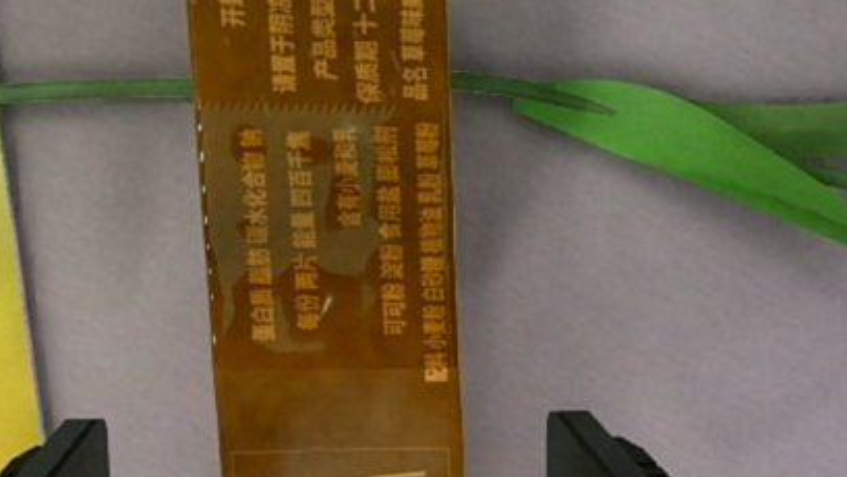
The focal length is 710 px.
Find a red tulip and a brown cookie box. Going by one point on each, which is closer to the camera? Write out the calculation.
Red tulip: at (628, 127), depth ~ 18.0 cm
Brown cookie box: at (365, 382), depth ~ 13.8 cm
Compare the depths: 13.8 < 18.0
Closer: brown cookie box
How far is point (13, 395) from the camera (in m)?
0.191
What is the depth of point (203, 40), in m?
0.129
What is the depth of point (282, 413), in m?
0.138
